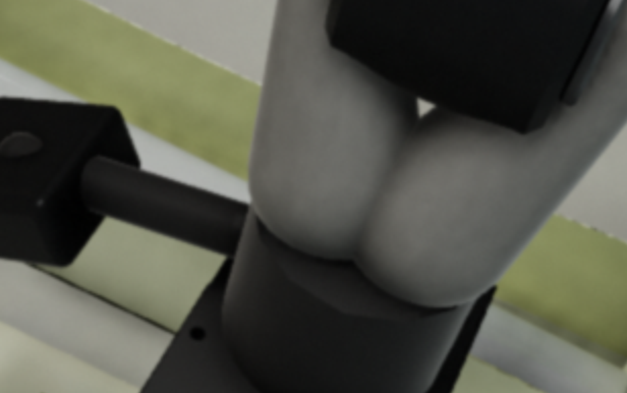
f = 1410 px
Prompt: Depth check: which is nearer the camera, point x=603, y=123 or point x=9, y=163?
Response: Point x=603, y=123 sits closer.

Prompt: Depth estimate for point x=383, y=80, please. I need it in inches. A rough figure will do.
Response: Roughly 12 inches from the viewpoint.

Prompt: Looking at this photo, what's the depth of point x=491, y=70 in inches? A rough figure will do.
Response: Its depth is about 11 inches.

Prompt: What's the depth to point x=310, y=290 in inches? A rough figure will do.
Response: Maybe 12 inches.

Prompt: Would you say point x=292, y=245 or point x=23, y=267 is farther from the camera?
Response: Point x=23, y=267 is more distant.

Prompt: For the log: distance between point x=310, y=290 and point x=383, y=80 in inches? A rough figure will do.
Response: Straight line: 2 inches.

